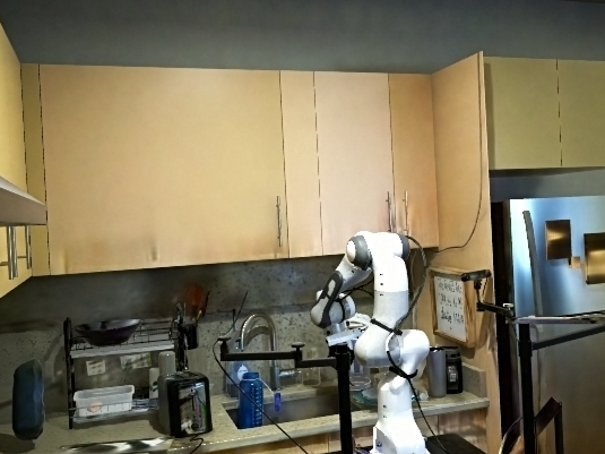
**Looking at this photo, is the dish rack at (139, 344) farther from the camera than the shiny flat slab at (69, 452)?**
yep

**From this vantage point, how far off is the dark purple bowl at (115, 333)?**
Roughly 2.51 m from the viewpoint.

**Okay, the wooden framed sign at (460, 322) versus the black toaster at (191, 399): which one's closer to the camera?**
The black toaster, by the look of it.

